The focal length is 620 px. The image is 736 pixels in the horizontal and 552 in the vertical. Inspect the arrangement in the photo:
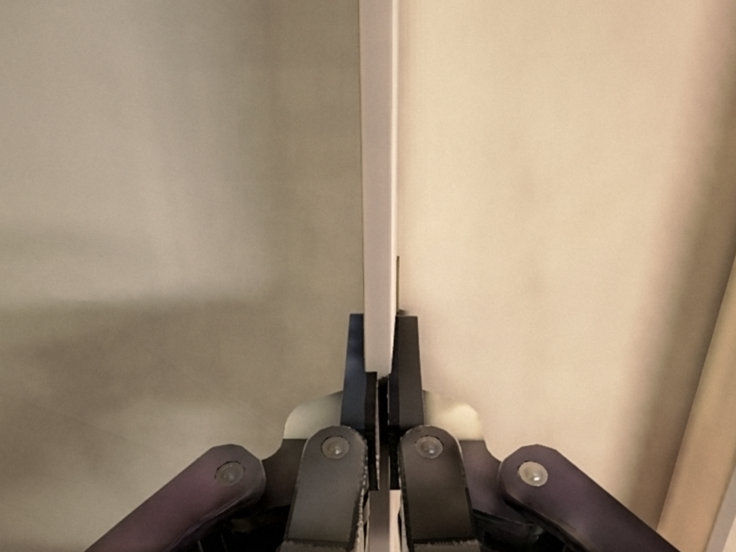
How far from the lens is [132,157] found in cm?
19.3

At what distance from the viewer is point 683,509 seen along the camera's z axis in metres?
0.175

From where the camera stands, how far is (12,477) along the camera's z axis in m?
0.257

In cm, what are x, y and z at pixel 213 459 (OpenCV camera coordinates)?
(-2.8, 3.3, 11.4)

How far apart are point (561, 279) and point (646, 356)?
0.115ft

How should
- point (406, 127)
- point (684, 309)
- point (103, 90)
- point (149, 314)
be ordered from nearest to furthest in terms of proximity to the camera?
1. point (406, 127)
2. point (684, 309)
3. point (103, 90)
4. point (149, 314)

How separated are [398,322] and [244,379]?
0.327 ft

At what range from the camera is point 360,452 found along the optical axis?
0.377 ft

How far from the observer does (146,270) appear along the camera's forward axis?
0.692ft

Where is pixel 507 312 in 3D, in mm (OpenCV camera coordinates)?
(36, 9, 158)

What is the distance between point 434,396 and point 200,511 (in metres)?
0.053

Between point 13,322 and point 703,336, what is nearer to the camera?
point 703,336

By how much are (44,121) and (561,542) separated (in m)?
0.180

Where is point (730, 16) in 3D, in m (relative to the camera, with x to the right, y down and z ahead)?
(0.075, -0.053, 0.125)

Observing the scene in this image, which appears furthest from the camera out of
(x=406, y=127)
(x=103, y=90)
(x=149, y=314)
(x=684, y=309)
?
(x=149, y=314)

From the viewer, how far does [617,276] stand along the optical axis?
15.3 centimetres

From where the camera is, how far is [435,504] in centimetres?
10.6

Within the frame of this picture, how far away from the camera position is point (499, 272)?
15.3 cm

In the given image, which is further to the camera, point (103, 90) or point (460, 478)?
point (103, 90)

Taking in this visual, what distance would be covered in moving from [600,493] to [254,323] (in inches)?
5.49

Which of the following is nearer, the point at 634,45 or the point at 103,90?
the point at 634,45

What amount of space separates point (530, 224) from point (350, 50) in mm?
73

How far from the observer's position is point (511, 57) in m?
0.130
